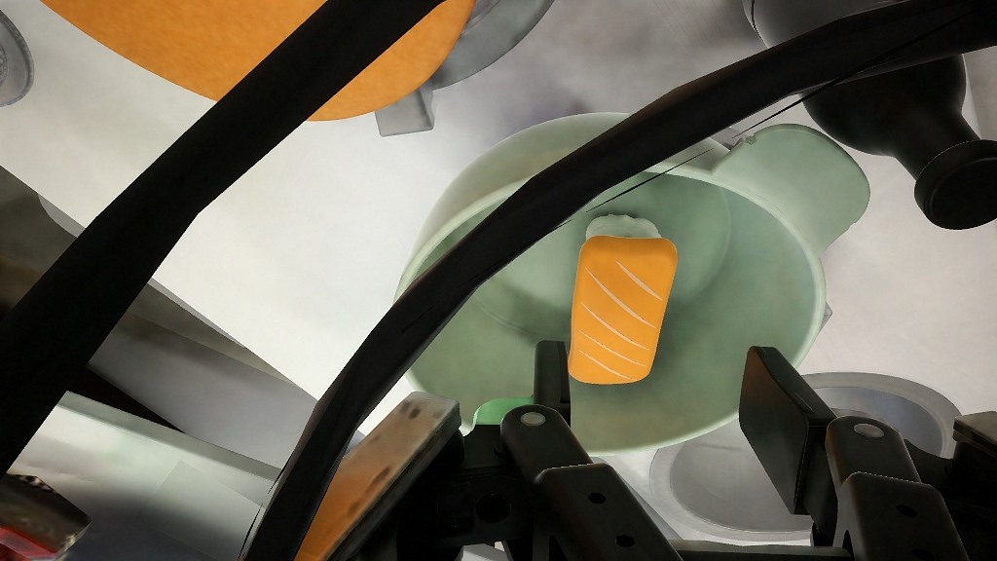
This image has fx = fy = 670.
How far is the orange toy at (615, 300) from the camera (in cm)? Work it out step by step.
Physical size ~ 2.7 cm
Endpoints: (574, 292), (664, 310)
Size in the image = sqrt((664 - 574)**2 + (310 - 292)**2) = 92 px
Depth = focal length * physical size / size in the image = 670 * 2.7 / 92 = 19.7 cm
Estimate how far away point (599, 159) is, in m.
0.060
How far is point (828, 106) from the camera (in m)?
0.150
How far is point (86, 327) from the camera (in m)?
0.036
